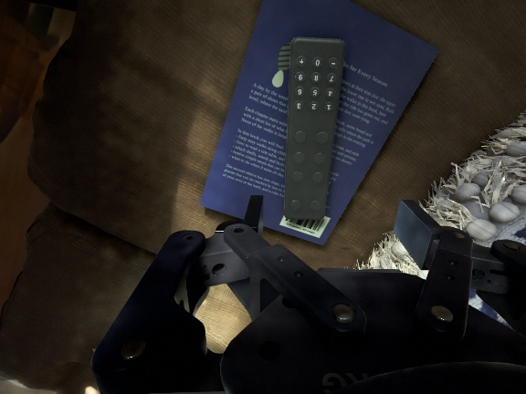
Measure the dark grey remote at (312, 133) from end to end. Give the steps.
True size ≈ 16.8 cm
Opposite edges: (308, 219), (318, 38)
Apparent size = √((318 - 308)² + (219 - 38)²) = 181 px
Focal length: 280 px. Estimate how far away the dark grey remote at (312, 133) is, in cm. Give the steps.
Distance from the camera = focal length · true size / apparent size = 280 · 16.8 / 181 = 26.0 cm
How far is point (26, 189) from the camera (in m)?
0.874
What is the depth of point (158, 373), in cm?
6.3
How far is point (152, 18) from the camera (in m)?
0.235
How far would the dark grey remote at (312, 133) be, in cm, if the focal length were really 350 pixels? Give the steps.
Distance from the camera = focal length · true size / apparent size = 350 · 16.8 / 181 = 32.5 cm
